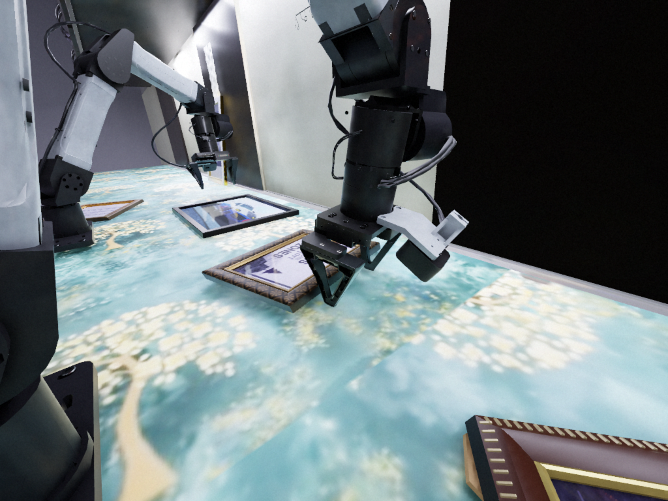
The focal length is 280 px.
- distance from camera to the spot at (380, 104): 0.252 metres
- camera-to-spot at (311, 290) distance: 0.319 metres
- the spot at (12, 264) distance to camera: 0.106 metres
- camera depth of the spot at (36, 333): 0.116 metres
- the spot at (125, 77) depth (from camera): 0.622 metres
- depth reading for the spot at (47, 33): 0.573 metres
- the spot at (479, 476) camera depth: 0.151 metres
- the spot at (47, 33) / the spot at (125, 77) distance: 0.145 metres
